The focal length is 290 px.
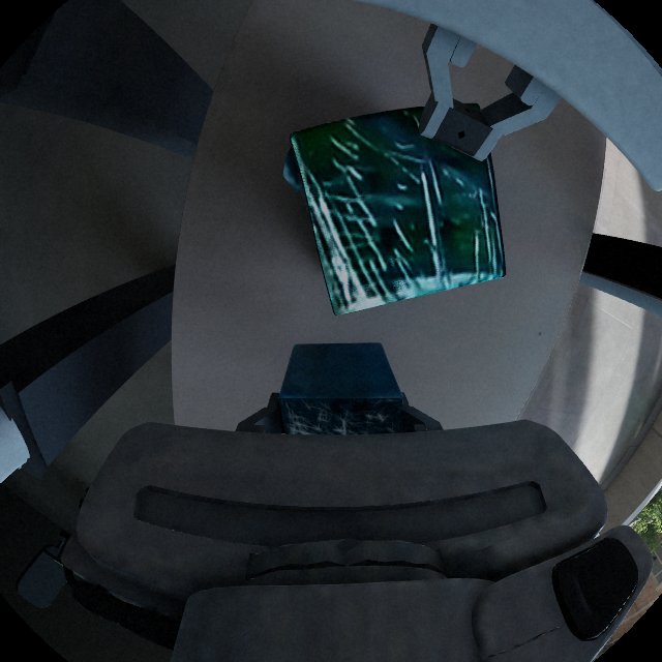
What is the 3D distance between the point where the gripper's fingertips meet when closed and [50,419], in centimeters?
43.2

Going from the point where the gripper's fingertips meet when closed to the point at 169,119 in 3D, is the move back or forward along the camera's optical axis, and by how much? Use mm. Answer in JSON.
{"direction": "forward", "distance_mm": 204}

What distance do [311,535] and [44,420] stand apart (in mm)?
445

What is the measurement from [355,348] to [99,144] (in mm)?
1298

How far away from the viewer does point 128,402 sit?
113.1cm

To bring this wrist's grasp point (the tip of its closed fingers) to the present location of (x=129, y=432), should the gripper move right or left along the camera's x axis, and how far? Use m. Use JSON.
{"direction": "left", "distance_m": 0.095}

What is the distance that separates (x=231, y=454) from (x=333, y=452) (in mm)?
39

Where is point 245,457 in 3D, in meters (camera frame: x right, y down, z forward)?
(-0.032, 0.047, 0.099)

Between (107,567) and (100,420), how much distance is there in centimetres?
168.3

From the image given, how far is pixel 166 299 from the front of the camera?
24.57 inches

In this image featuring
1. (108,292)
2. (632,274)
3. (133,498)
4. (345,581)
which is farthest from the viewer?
(108,292)

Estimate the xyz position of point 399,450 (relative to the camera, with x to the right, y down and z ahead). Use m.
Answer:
(0.026, 0.046, 0.103)

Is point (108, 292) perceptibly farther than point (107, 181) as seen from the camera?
No

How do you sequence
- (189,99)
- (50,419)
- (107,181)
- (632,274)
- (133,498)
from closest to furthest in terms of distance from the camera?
1. (133,498)
2. (632,274)
3. (50,419)
4. (189,99)
5. (107,181)

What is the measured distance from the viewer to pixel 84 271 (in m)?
0.90

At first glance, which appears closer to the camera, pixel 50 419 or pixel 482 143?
pixel 482 143

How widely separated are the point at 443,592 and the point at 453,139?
5.40 inches

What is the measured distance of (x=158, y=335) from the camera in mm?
626

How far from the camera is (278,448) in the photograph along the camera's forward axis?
104 mm

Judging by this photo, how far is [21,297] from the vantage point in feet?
2.99

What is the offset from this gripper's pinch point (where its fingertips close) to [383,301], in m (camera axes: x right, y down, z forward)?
(0.019, -0.055, -0.041)

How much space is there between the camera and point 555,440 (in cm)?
9.3

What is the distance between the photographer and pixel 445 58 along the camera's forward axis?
0.198 ft

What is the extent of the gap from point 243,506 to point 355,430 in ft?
0.21

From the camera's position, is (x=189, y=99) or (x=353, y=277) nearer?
(x=353, y=277)

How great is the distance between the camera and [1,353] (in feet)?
0.76

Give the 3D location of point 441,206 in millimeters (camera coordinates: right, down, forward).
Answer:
(47, -54, 112)
